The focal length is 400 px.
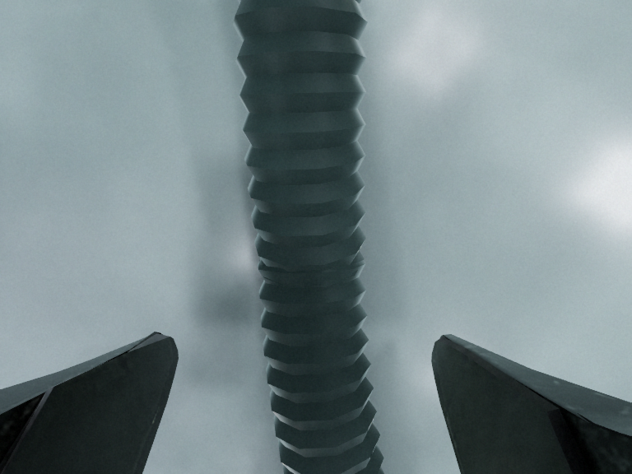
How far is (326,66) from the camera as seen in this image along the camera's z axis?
0.099 meters

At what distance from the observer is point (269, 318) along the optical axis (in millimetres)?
127

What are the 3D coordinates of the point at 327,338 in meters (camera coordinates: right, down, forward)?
(0.003, 0.031, 0.121)

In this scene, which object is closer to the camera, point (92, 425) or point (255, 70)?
point (92, 425)

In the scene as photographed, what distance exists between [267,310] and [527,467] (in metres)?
0.081

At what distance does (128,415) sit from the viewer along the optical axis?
94 mm

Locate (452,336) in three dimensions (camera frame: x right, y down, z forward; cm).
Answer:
(3.9, 2.8, 11.5)

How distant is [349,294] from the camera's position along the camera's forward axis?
123 mm

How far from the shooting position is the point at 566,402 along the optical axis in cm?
6.3

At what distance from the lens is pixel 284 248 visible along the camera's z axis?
117 millimetres

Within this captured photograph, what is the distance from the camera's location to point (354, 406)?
0.412ft

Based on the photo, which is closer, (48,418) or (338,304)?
(48,418)

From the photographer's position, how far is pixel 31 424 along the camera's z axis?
0.208 ft

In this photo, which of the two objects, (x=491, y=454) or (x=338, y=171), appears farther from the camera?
(x=338, y=171)

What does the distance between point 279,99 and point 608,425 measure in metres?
0.089

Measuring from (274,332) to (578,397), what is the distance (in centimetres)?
8.1

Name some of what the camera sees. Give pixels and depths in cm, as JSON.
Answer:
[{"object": "dark vacuum hose", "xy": [296, 97], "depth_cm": 9.9}]

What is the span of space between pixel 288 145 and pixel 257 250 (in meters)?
0.037
